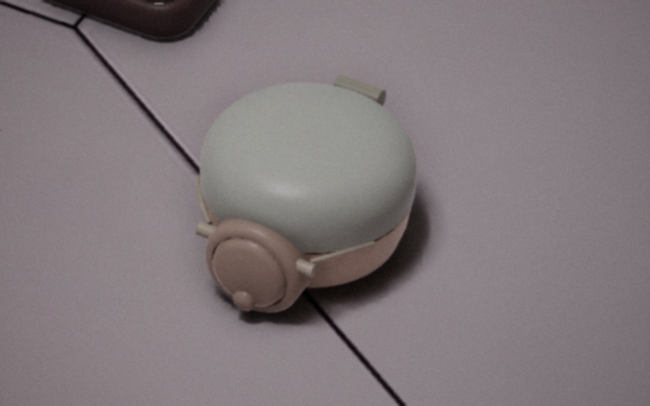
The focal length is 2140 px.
<question>Could you estimate how far the bottle cap @ (273, 164) is from the camera?</question>
<answer>572 mm</answer>
<question>depth of the spot at (493, 345)</question>
<answer>580 mm</answer>
<question>Is the spot at (464, 380) or the spot at (341, 46) the nearer one?</question>
<answer>the spot at (464, 380)</answer>
<question>I want to know how far the spot at (307, 349) is from the camera.</question>
<answer>579 mm</answer>
<question>How much distance lies between the bottle cap @ (273, 164) and the spot at (493, 345), point to point?</question>
<answer>77 mm</answer>
<question>So how far away from us is the spot at (328, 203) in this picture?</question>
<answer>567 mm</answer>
<question>What's the distance from my viewpoint to the spot at (347, 150)?</question>
<answer>577 mm</answer>
